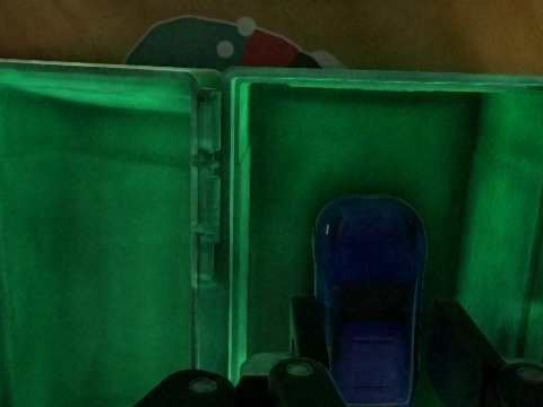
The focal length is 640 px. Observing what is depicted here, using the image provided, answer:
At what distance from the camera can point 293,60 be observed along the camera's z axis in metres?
0.187

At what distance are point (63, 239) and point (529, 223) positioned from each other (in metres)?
0.130

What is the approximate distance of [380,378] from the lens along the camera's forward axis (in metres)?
0.185

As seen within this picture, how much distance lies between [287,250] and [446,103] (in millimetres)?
64

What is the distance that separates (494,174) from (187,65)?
92mm

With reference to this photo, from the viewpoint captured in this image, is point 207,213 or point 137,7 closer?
point 207,213

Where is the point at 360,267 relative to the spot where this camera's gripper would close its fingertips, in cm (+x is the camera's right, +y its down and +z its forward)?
(-0.1, -1.6, 1.2)

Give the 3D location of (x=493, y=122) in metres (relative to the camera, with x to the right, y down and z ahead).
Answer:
(0.061, -0.022, 0.176)

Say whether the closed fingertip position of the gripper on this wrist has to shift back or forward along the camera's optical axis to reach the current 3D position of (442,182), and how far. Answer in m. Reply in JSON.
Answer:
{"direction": "forward", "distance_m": 0.023}

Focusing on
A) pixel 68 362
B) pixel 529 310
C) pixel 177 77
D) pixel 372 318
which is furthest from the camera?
pixel 68 362

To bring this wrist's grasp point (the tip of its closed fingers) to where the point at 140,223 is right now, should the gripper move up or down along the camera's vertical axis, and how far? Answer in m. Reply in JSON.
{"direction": "up", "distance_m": 0.028}

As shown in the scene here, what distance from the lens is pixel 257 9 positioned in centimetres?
18.3

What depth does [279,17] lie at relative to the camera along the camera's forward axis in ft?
0.603

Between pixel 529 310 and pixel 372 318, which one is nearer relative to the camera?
pixel 529 310

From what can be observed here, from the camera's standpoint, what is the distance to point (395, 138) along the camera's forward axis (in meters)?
0.189

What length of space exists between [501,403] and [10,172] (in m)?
0.136

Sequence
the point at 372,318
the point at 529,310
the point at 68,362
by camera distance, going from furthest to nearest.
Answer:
the point at 68,362 → the point at 372,318 → the point at 529,310

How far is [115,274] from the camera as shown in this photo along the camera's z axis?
198mm

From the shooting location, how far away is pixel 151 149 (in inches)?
7.20

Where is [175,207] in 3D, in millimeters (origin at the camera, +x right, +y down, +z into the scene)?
(-27, 1, 183)

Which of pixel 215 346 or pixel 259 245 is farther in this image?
pixel 259 245

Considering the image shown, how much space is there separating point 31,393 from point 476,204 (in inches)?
5.70

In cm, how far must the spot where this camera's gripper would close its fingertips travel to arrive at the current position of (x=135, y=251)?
7.4

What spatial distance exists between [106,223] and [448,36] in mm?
115

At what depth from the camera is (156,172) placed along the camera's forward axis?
0.601 feet

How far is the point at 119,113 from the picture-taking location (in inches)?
7.25

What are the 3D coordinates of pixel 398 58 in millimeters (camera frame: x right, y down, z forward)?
(37, -42, 187)
